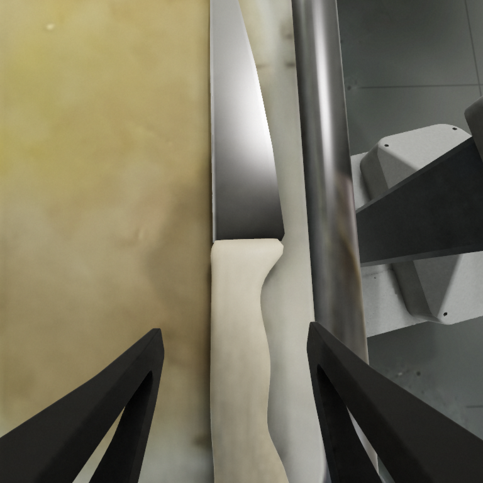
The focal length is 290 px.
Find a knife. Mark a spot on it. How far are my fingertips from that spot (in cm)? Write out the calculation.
Where the fingertips would meet: at (235, 336), depth ≈ 11.1 cm
Knife: at (240, 134), depth ≈ 16.3 cm
Forward = object depth − fingertip depth = 16.3 − 11.1 = 5.2 cm
Right of the fingertips ≈ 0.2 cm
Down from the fingertips ≈ -9.8 cm
Total distance = √(forward² + right² + down²) = √(5.2² + 0.2² + (-9.8)²) = 11.1 cm
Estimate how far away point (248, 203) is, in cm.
15.7
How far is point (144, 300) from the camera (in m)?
0.16
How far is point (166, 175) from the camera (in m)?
0.17
